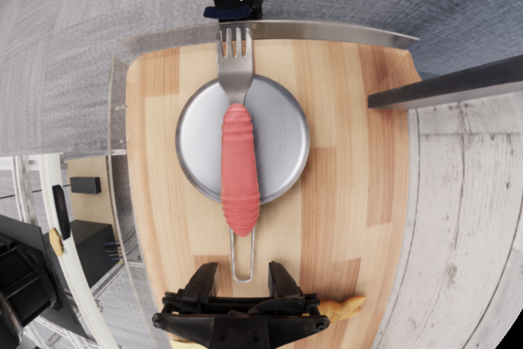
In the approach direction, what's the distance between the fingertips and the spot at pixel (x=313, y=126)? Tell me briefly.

0.4 inches ahead.

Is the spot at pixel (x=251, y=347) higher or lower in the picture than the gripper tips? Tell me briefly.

The spot at pixel (x=251, y=347) is lower in the picture.

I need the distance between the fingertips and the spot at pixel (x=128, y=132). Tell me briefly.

5.8 inches in a straight line.

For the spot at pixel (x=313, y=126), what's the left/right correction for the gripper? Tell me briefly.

Best guess: 2.2 inches to the right.

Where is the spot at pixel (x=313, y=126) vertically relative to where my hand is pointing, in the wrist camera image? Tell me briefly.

Estimate: 4.6 inches up.

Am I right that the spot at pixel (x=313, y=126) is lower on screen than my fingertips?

No.

